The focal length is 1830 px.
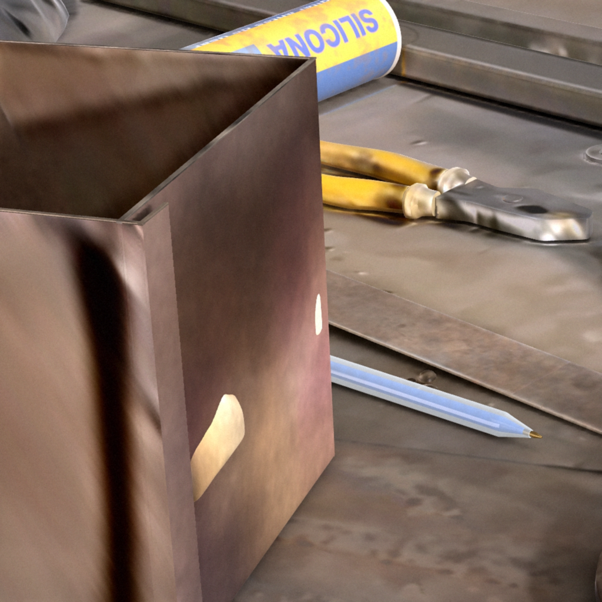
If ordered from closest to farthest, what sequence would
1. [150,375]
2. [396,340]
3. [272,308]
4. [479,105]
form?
[150,375]
[272,308]
[396,340]
[479,105]

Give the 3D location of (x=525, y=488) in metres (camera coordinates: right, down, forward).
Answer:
(0.082, 0.068, 0.665)

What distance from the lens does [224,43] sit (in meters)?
1.007

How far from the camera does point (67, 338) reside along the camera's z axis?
521 millimetres

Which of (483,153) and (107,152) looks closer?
(107,152)

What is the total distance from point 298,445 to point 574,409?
124 millimetres

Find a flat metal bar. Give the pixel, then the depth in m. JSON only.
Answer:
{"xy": [538, 373], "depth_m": 0.741}

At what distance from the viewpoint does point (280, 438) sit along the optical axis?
63.4cm

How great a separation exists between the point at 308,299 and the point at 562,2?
662 millimetres

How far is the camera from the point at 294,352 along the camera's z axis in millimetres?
638

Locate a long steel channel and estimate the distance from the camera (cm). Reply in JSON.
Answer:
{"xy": [485, 74], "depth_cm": 105.8}

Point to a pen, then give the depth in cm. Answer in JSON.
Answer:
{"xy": [346, 375], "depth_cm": 73.8}

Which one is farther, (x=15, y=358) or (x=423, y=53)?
(x=423, y=53)

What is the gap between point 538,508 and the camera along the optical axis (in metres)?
0.652

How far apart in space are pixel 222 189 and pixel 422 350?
0.724 feet

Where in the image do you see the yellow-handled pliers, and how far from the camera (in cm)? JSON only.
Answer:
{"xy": [412, 187], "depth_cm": 90.1}

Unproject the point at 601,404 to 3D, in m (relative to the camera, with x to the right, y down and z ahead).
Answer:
(0.118, 0.041, 0.715)

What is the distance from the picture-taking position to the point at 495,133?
101.6cm

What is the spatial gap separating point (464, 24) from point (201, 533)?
0.671 m

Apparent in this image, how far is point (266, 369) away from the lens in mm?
614

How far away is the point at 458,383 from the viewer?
74.3 cm
